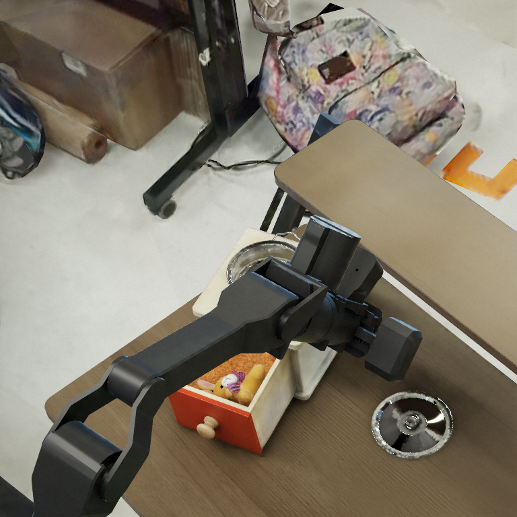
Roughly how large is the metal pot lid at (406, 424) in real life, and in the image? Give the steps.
Actual size: about 9.8 cm
Endpoints: (371, 424), (453, 424)
Apparent size = 453 - 371 = 82 px
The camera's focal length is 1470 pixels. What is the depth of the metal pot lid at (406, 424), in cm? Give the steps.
Distance = focal length * actual size / apparent size = 1470 * 9.8 / 82 = 175.7 cm
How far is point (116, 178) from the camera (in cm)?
315.9
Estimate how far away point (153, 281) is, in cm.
294.7
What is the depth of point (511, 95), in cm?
318.4
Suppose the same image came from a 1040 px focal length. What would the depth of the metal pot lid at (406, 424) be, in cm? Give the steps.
Distance = focal length * actual size / apparent size = 1040 * 9.8 / 82 = 124.3 cm
